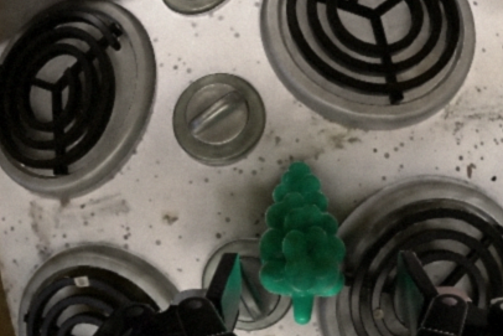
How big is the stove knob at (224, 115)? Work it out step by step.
True size ≈ 3.7 cm
Edges: (184, 115), (250, 115)
Size in the image = 250 - 184 = 66 px
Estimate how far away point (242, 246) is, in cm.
20.6
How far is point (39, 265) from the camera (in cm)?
20.6
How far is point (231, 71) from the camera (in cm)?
21.8
